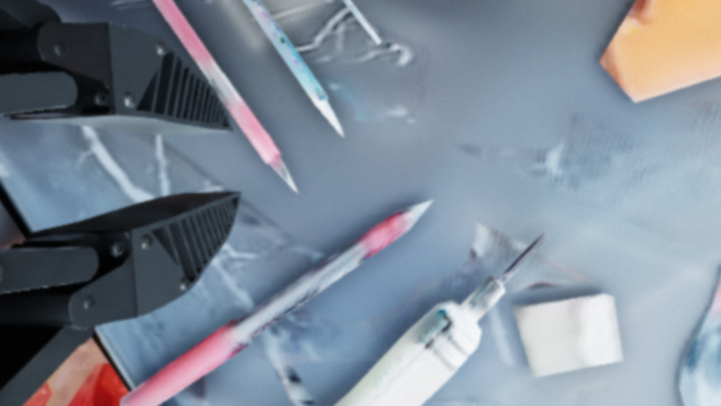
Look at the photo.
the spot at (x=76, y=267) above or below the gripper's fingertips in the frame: Below
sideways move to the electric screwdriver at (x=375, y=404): Right by 0.061 meters
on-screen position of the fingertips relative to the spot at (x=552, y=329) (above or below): Above
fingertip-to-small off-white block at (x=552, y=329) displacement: Right by 0.135 meters; down by 0.074 meters; forward by 0.046 meters
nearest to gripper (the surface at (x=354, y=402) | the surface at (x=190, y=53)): The surface at (x=190, y=53)
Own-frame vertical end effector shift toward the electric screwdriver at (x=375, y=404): Down
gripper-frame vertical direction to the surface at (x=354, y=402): Down
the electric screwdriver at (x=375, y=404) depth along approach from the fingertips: 0.022 meters
